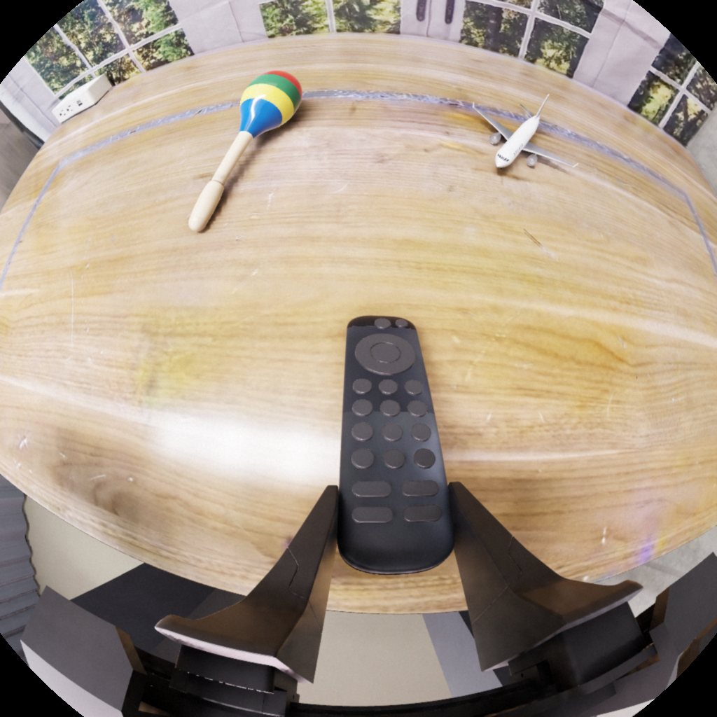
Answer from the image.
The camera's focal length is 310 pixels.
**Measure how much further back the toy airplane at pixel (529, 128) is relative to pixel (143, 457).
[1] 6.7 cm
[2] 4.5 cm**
[2] 4.5 cm

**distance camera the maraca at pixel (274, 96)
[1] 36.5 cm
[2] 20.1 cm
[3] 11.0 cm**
[2] 20.1 cm

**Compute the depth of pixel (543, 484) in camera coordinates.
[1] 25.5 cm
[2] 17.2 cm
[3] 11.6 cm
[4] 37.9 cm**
[2] 17.2 cm

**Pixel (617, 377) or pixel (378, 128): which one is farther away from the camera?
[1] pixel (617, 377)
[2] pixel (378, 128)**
[2] pixel (378, 128)

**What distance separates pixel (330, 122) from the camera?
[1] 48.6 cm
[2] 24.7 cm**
[2] 24.7 cm

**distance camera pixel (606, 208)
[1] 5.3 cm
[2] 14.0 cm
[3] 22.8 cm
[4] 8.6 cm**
[3] 22.8 cm

